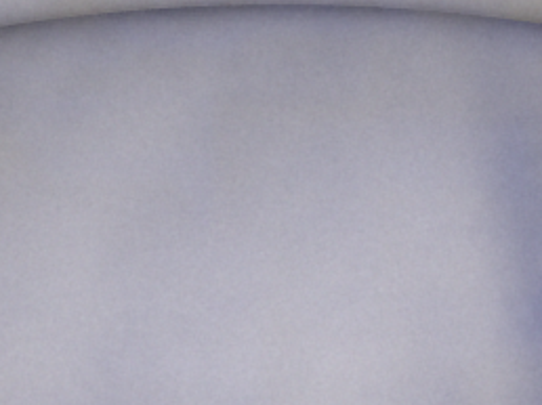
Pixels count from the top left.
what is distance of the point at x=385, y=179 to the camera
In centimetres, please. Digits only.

20.2

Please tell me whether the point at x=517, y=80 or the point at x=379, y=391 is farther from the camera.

point at x=517, y=80

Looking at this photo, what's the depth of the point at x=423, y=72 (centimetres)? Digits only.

22.4

